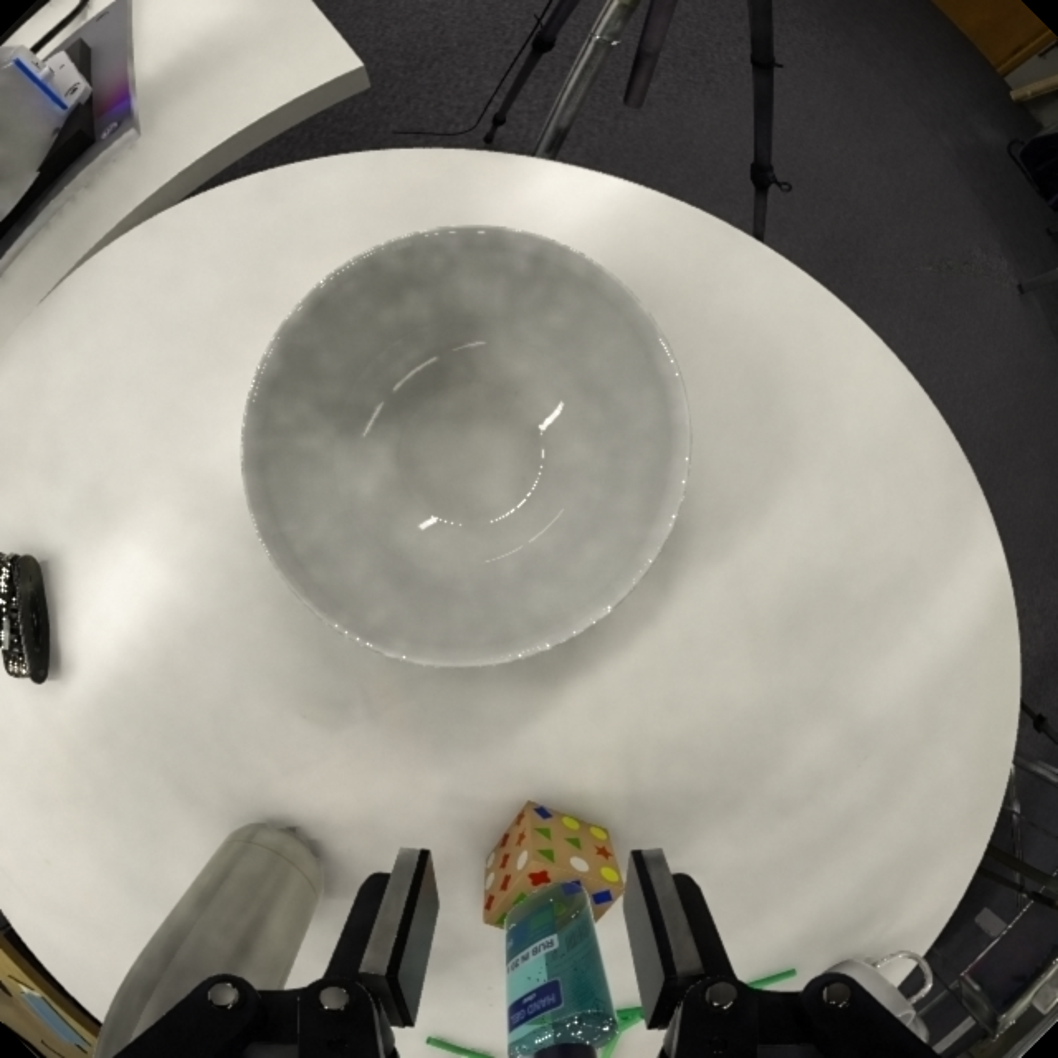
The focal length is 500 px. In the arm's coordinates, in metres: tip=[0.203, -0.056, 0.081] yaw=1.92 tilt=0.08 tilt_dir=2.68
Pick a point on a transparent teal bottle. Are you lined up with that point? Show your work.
Transparent teal bottle: pixel (548, 992)
Where the gripper would land: (511, 672)
Offset right in the picture ≈ 0.009 m
Offset up in the picture ≈ -0.096 m
Picture right, in the arm's axes = (cos(yaw), sin(yaw)) = (cos(1.92), sin(1.92)) = (-0.342, 0.940)
Picture up, in the arm's axes = (-sin(yaw), cos(yaw)) = (-0.940, -0.342)
Move = offset right × picture right + offset up × picture up = 0.009 × (-0.342, 0.940) + (-0.096) × (-0.940, -0.342) = (0.087, 0.041) m
Goal = tip + move = (0.203, -0.056) + (0.087, 0.041) = (0.290, -0.015) m
Length of the move = √(0.087² + 0.041²) = 0.096 m
Lined up (within 0.02 m)? 0.096 ≥ 0.02, so no
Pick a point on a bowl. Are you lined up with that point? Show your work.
Bowl: pixel (488, 475)
Where the gripper would land: (511, 672)
Offset right in the picture ≈ -0.011 m
Offset up in the picture ≈ 0.098 m
Picture right, in the arm's axes = (cos(yaw), sin(yaw)) = (cos(1.92), sin(1.92)) = (-0.342, 0.940)
Picture up, in the arm's axes = (-sin(yaw), cos(yaw)) = (-0.940, -0.342)
Move = offset right × picture right + offset up × picture up = -0.011 × (-0.342, 0.940) + 0.098 × (-0.940, -0.342) = (-0.088, -0.044) m
Goal = tip + move = (0.203, -0.056) + (-0.088, -0.044) = (0.115, -0.100) m
Length of the move = √((-0.088)² + (-0.044)²) = 0.098 m
Lined up (within 0.02 m)? 0.098 ≥ 0.02, so no
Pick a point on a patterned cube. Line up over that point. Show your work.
Patterned cube: pixel (581, 843)
Where the gripper would land: (511, 672)
Offset right in the picture ≈ 0.035 m
Offset up in the picture ≈ -0.091 m
Picture right, in the arm's axes = (cos(yaw), sin(yaw)) = (cos(1.92), sin(1.92)) = (-0.342, 0.940)
Picture up, in the arm's axes = (-sin(yaw), cos(yaw)) = (-0.940, -0.342)
Move = offset right × picture right + offset up × picture up = 0.035 × (-0.342, 0.940) + (-0.091) × (-0.940, -0.342) = (0.074, 0.064) m
Goal = tip + move = (0.203, -0.056) + (0.074, 0.064) = (0.277, 0.008) m
Length of the move = √(0.074² + 0.064²) = 0.098 m
Lined up to begin with (within 0.02 m)? 0.098 ≥ 0.02, so no
